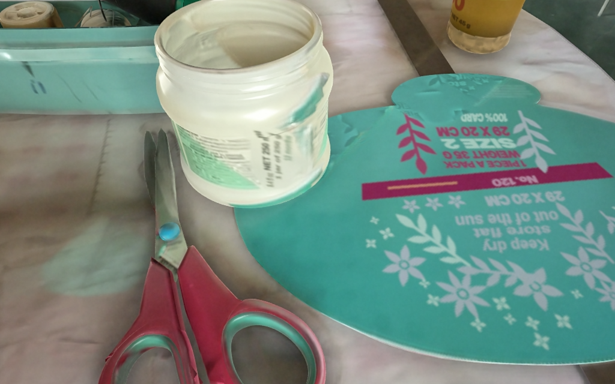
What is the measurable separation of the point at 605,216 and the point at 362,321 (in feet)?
0.48

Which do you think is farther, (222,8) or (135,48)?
(135,48)

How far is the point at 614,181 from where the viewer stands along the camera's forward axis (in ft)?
0.81

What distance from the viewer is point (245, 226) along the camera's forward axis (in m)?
0.23

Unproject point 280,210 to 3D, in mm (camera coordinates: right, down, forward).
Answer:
(-15, 10, 235)

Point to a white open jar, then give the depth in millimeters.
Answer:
(265, 153), 208 millimeters

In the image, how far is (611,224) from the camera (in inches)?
8.87

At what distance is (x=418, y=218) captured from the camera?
229 millimetres

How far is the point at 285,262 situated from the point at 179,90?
96 millimetres

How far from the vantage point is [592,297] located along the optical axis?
7.77 inches

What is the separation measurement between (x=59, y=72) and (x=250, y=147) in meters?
0.15

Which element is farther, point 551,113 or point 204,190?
point 551,113

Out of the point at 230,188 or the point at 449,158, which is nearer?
the point at 230,188

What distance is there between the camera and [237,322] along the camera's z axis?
18.3cm

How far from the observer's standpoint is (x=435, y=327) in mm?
188

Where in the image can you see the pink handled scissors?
(161,311)

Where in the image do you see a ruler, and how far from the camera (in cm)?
(405, 26), 37.3 cm

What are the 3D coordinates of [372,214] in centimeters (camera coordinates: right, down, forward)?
(3.5, 1.2, 23.1)

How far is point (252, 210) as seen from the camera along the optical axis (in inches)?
9.26

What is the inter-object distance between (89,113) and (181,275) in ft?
0.53
